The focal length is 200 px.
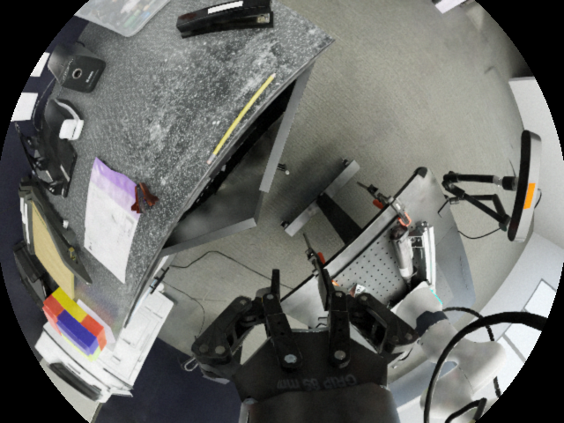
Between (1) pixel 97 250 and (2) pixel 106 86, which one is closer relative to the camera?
(2) pixel 106 86

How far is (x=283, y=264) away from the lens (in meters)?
1.38

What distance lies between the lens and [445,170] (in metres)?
1.18

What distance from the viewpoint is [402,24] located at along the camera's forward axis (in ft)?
2.64

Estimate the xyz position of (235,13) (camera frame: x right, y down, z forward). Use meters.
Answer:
(-0.071, -0.304, 0.188)

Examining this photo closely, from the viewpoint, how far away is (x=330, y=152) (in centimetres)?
113.9

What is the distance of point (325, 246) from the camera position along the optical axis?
134.2 centimetres

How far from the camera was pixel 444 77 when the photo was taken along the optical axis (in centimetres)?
93.2

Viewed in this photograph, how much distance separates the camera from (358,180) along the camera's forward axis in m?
1.20

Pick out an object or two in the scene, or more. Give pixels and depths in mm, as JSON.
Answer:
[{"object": "yellow pencil", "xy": [256, 94], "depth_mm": 270}, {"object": "black stapler", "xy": [192, 20], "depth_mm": 186}, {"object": "paper trimmer", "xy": [65, 242], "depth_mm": 299}, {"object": "black hole punch", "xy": [62, 174], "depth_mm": 273}, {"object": "gray cylinder", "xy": [400, 254], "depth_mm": 443}]

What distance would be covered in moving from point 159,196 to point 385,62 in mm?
1486

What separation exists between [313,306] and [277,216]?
76.7 cm

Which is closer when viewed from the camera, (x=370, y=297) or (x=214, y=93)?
(x=370, y=297)

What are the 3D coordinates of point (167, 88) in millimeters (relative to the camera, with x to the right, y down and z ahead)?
(-202, -217, 260)

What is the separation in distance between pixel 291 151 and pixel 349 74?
0.64 metres

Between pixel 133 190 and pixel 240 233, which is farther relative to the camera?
pixel 240 233

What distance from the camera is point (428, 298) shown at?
44.3cm

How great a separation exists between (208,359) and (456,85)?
82.16 inches
